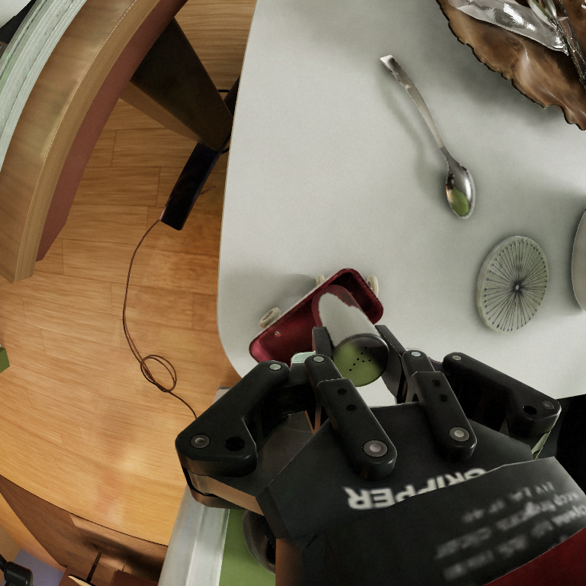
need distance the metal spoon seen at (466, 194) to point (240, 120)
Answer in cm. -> about 19.8 centimetres
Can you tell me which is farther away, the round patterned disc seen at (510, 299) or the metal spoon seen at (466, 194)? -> the round patterned disc
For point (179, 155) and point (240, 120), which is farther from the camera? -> point (179, 155)
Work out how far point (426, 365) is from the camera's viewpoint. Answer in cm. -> about 11.3 centimetres
